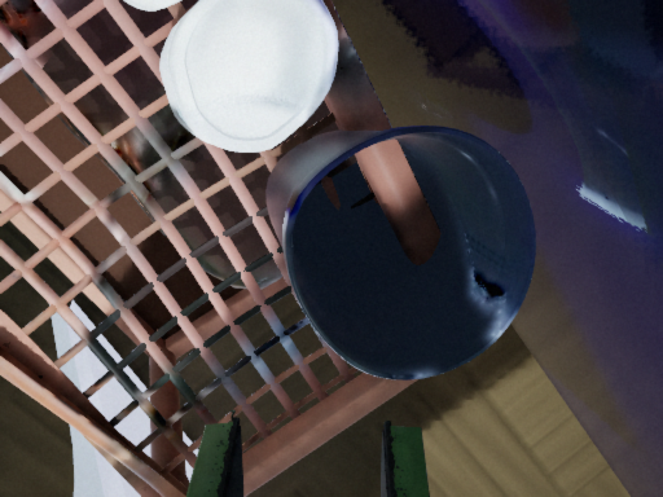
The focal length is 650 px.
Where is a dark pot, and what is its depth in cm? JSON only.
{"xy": [351, 306], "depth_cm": 28.2}
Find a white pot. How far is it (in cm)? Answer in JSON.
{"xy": [285, 48], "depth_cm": 23.1}
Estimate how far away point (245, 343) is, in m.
0.306
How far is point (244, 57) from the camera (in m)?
0.228
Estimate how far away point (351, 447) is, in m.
0.745
